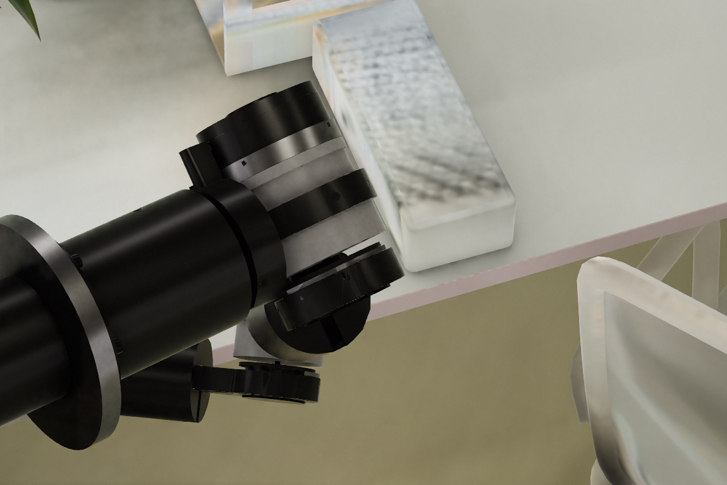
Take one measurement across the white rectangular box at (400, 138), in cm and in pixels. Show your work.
Real span: about 12.5 cm
Endpoints: (355, 160), (469, 106)
Span in pixels = sqrt((469 - 355)^2 + (160 - 106)^2) = 126 px
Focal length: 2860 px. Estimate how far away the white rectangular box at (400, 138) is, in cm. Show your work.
Distance = focal length * real span / span in pixels = 2860 * 12.5 / 126 = 283.7 cm
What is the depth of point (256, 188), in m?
2.00
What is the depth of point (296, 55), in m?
2.90
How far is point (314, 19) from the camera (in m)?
2.87
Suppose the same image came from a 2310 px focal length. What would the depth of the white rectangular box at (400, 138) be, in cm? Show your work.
Distance = focal length * real span / span in pixels = 2310 * 12.5 / 126 = 229.2 cm
